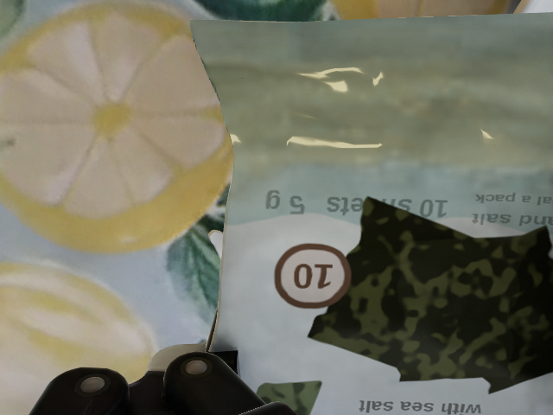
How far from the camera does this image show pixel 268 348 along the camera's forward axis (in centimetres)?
12.4

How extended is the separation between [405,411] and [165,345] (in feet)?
0.307

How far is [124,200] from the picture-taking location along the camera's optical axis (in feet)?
0.591

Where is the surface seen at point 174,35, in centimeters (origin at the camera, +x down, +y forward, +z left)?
(-5.1, 17.2, 3.0)

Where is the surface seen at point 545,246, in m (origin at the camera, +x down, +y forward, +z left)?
(0.008, 0.117, -0.054)

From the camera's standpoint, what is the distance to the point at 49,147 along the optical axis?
0.169m

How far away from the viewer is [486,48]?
0.123 m

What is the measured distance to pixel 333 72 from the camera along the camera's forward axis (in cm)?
12.0

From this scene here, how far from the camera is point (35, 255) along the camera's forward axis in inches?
6.93

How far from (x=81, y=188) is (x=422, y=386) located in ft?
0.368

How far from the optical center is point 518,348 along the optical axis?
4.94 inches

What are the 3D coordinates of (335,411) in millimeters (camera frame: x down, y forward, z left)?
(46, 132, -14)

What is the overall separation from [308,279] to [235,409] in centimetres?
3.2

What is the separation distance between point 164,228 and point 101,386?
8.6cm

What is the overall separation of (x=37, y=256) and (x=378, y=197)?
4.45 inches

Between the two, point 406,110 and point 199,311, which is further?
point 199,311

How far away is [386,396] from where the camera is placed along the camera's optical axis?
0.428ft

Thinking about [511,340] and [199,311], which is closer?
[511,340]

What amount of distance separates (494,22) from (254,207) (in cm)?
6.5

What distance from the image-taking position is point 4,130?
0.165 meters

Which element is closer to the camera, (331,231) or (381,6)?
(331,231)
